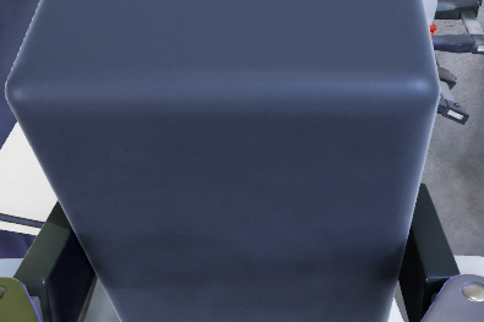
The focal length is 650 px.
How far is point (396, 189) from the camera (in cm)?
12.5
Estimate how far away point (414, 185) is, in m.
0.13
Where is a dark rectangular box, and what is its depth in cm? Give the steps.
Pixel: (232, 107)
Edge pixels: (24, 133), (431, 133)
Span in the image = 431 - 24 = 407 px
True span ~ 7.1 cm
Distance from the camera = focal length * true span / span in the image = 650 * 7.1 / 407 = 11.3 cm
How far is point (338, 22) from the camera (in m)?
0.12
